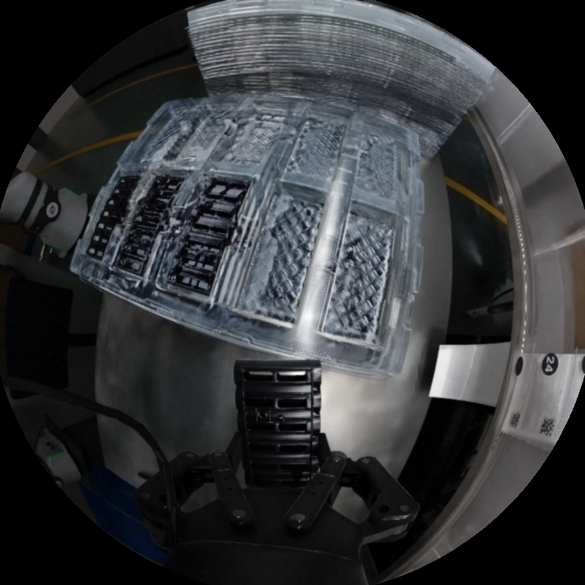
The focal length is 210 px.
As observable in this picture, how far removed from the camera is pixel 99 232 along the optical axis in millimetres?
222

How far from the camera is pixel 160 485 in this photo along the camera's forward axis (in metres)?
0.060

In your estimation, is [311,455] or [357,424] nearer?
[311,455]

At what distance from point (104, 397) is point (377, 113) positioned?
33.53 inches

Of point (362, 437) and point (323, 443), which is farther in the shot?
point (362, 437)

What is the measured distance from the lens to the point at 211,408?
0.306m

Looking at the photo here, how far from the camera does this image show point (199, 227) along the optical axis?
241 millimetres

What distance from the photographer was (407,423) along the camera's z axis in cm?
30.5

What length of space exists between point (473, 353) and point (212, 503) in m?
0.353

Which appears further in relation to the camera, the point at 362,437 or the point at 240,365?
the point at 362,437

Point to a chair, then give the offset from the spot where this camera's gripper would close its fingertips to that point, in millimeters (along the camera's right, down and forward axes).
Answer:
(56, 297), offset (-749, -110, 212)

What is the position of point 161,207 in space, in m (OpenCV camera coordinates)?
(-0.188, -0.122, 0.244)

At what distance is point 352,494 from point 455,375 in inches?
12.83

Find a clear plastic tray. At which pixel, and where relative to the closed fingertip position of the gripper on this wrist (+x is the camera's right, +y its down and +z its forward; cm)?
[309, 255], offset (3.0, -17.0, 9.1)

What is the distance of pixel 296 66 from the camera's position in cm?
20.7

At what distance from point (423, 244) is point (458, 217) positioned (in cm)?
139.3

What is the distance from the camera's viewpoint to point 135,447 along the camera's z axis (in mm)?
284

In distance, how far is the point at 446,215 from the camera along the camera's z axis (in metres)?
0.362

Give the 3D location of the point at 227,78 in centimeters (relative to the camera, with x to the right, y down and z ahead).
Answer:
(-11.9, -39.1, 22.4)
